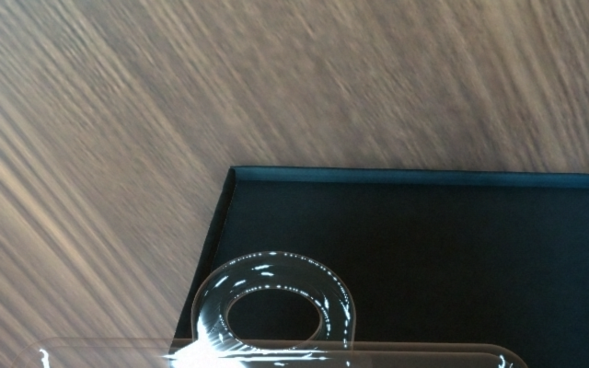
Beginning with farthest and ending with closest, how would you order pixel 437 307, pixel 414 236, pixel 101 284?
1. pixel 101 284
2. pixel 414 236
3. pixel 437 307

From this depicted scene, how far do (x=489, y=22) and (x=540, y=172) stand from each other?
0.162ft

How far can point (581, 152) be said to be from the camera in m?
0.176

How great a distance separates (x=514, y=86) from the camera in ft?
0.548

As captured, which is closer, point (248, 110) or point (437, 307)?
point (437, 307)

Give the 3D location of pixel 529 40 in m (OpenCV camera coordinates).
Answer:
(0.063, -0.038, 0.160)

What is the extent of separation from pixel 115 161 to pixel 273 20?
2.55 inches

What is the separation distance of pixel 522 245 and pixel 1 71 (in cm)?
14.9

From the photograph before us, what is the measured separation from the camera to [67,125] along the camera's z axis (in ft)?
0.579

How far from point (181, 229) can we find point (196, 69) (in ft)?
0.179

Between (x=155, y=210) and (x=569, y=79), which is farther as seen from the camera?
(x=155, y=210)

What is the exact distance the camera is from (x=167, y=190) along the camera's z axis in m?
0.187

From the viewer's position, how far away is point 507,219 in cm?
16.4

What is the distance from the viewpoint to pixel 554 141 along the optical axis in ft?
0.574

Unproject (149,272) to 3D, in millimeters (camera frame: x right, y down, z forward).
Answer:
(-49, 30, 203)

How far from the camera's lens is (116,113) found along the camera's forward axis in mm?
174

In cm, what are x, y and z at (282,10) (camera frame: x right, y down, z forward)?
(-0.3, -4.6, 15.8)

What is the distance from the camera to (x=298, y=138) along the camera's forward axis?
0.580ft

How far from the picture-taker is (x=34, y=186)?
18.7 centimetres

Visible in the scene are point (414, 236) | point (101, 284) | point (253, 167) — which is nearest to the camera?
point (414, 236)

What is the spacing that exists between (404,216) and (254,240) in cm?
4.2

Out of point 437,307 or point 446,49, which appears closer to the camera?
point 437,307

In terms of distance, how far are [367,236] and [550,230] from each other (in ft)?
0.161
